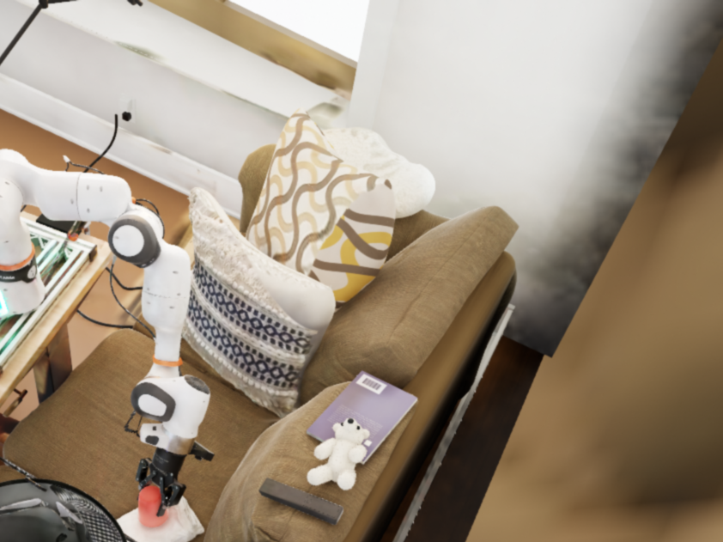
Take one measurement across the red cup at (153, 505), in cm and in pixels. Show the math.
Real span ~ 10.3 cm
Edges: (153, 486), (153, 527)
Span in pixels = 527 - 486 = 41 px
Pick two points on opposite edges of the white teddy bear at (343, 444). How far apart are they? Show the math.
Real span ~ 14.7 cm
Edges: (329, 481), (353, 418)
Span in pixels = sqrt((353 - 329)**2 + (481 - 418)**2) = 67 px
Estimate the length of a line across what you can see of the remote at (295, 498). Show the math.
Real span ~ 18.5 cm
Edges: (261, 484), (340, 516)
Span in pixels = sqrt((340 - 261)**2 + (516 - 484)**2) = 85 px
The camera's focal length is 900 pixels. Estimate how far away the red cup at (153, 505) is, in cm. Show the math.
Distance = focal length * real span / span in pixels = 900 * 10.3 / 41 = 226.1 cm
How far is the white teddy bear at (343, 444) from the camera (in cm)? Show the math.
Distance = focal length * real span / span in pixels = 900 * 14.7 / 67 = 197.5 cm
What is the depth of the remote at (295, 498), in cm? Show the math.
Distance = focal length * real span / span in pixels = 900 * 18.5 / 85 = 195.9 cm
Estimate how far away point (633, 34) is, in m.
2.437
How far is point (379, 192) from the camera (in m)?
2.325
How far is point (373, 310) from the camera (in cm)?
234.8
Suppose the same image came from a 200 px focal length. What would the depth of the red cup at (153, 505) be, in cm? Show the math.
Distance = focal length * real span / span in pixels = 200 * 10.3 / 41 = 50.2 cm
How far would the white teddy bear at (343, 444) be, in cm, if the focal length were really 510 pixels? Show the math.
Distance = focal length * real span / span in pixels = 510 * 14.7 / 67 = 111.9 cm
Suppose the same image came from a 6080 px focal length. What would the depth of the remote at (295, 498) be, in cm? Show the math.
Distance = focal length * real span / span in pixels = 6080 * 18.5 / 85 = 1323.3 cm
